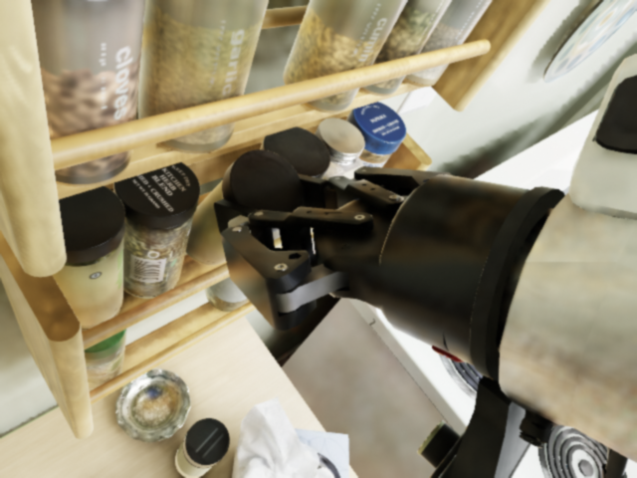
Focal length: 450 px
**Question:** The wooden spice shelf at column 49, row 308 and the dish at column 157, row 389: which one is nearer to the camera?
**Answer:** I'd say the wooden spice shelf.

**Question:** Find the depth of the spot at pixel column 6, row 357. (in centimeters)
**Answer:** The spot at pixel column 6, row 357 sits about 39.9 cm away.

**Question:** I'd like the distance from the camera to the spot at pixel column 277, row 353. (in centimeters)
**Answer:** It's about 152.6 cm away.

**Question:** Say whether the spot at pixel column 348, row 100 is located less than 10 cm from the camera that shot this. Yes or no?
**Answer:** No.

**Question:** Roughly how far is the wooden spice shelf at column 49, row 308 from the spot at pixel column 570, row 153 in the actual scene in centimeters?
**Answer:** 96.3 cm

**Question:** How far apart, point to point, are the spot at pixel column 402, row 290 and the dish at column 157, row 389 in centimeters?
**Answer:** Roughly 53.3 cm.

**Question:** Depth comparison between the spot at pixel column 402, row 290 and the spot at pixel column 570, row 153: which is farther?
**Answer:** The spot at pixel column 570, row 153.

